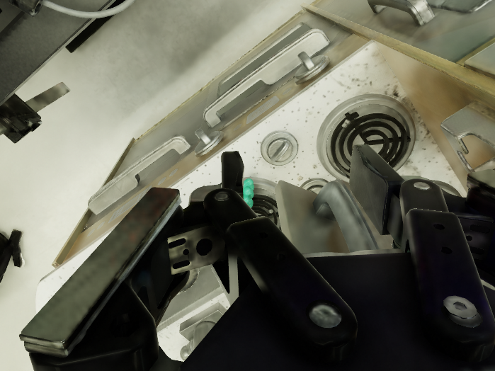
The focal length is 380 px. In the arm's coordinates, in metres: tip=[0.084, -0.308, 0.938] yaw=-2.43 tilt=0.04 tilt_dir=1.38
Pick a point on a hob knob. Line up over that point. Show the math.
Hob knob: at (281, 146)
Where the gripper would land: (243, 7)
Error right in the image: about 0.034 m
Error up in the image: about -0.140 m
Image right, in the arm's axes = (cos(yaw), sin(yaw)) = (cos(-2.43), sin(-2.43)) = (-0.757, -0.653)
Image up, in the arm's axes = (-sin(yaw), cos(yaw)) = (0.653, -0.757)
Move = error right * image right + error up * image up = 0.034 * (-0.757, -0.653) + (-0.140) * (0.653, -0.757) = (-0.117, 0.084) m
Goal = tip + move = (0.084, -0.308) + (-0.117, 0.084) = (-0.033, -0.224) m
Distance to move = sqrt((-0.117)^2 + 0.084^2) = 0.144 m
Lined up before the move (within 0.02 m)? 0.144 >= 0.02, so no
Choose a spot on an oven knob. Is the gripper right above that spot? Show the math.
Oven knob: at (300, 73)
Where the gripper would land: (243, 7)
Error right in the image: about 0.066 m
Error up in the image: about -0.053 m
Image right, in the arm's axes = (cos(yaw), sin(yaw)) = (cos(-2.43), sin(-2.43)) = (-0.757, -0.653)
Image up, in the arm's axes = (-sin(yaw), cos(yaw)) = (0.653, -0.757)
Move = error right * image right + error up * image up = 0.066 * (-0.757, -0.653) + (-0.053) * (0.653, -0.757) = (-0.085, -0.003) m
Goal = tip + move = (0.084, -0.308) + (-0.085, -0.003) = (-0.001, -0.311) m
Distance to move = sqrt((-0.085)^2 + (-0.003)^2) = 0.085 m
Lined up (within 0.02 m)? 0.085 >= 0.02, so no
